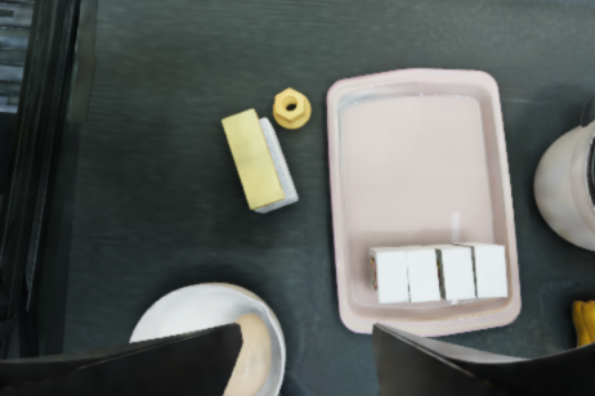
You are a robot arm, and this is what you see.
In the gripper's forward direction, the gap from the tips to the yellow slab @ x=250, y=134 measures 4.8 in.
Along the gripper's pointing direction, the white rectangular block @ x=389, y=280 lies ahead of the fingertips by 2.6 in.
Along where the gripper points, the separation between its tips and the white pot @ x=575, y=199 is 3.3 in.
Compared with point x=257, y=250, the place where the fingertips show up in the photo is lower.
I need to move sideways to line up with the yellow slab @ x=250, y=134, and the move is 2.0 in to the left.
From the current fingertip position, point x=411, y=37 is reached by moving 3.4 in to the right, 5.8 in up and 7.7 in forward.
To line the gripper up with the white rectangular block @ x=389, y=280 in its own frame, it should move 2.1 in to the right and 1.0 in down.
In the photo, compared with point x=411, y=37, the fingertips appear lower.
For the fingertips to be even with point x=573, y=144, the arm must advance 4.2 in.
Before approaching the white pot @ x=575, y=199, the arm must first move 7.1 in to the right and 1.2 in up.
